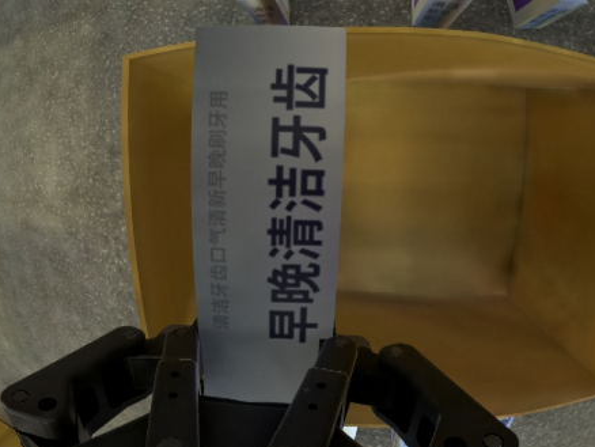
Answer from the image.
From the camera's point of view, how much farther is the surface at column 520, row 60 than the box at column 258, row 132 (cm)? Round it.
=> About 11 centimetres further away.
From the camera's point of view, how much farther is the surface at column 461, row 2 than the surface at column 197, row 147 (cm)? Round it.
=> About 20 centimetres further away.
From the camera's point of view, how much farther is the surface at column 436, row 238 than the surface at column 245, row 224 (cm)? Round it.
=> About 35 centimetres further away.
